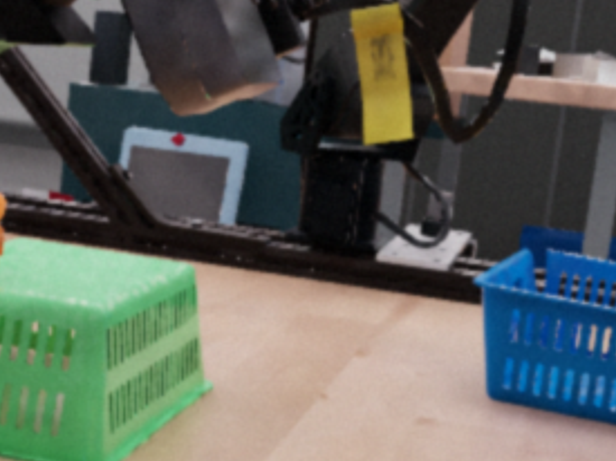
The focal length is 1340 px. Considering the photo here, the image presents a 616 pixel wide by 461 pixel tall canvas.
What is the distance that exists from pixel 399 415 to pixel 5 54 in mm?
490

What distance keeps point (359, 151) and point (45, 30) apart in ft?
1.924

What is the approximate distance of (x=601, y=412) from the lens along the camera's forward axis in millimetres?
646

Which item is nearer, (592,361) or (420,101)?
(592,361)

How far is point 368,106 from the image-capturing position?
0.346m

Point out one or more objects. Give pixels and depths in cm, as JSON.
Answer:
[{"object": "green basket", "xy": [140, 365], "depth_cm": 53.2}]

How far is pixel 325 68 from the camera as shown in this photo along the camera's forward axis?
0.931m

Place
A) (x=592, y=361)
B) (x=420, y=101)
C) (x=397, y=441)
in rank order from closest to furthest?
(x=397, y=441)
(x=592, y=361)
(x=420, y=101)

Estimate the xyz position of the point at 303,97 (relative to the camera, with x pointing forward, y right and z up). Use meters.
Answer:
(0.943, -0.004, 0.093)

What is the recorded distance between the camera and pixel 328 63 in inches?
36.53

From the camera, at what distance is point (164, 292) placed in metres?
0.563

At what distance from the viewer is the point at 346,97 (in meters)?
0.903

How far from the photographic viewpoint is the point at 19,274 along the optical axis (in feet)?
1.757

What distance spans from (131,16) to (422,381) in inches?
15.75

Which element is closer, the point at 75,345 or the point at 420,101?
the point at 75,345

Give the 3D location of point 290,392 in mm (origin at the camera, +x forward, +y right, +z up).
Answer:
(636, -9, -77)

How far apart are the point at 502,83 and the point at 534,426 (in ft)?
0.825

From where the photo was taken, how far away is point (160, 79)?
32.6cm
